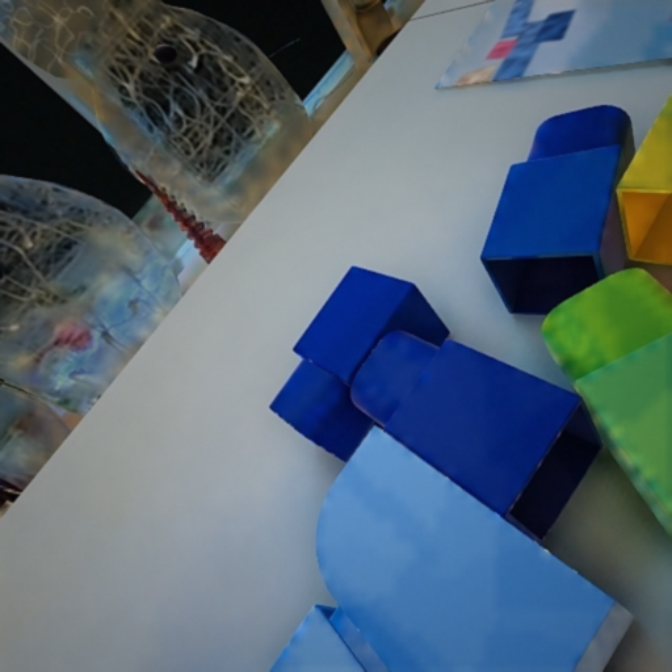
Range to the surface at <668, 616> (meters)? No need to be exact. About 0.09 metres
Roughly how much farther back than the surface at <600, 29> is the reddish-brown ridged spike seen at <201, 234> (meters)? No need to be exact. About 0.79 metres
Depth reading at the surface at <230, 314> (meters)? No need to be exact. About 0.25 metres
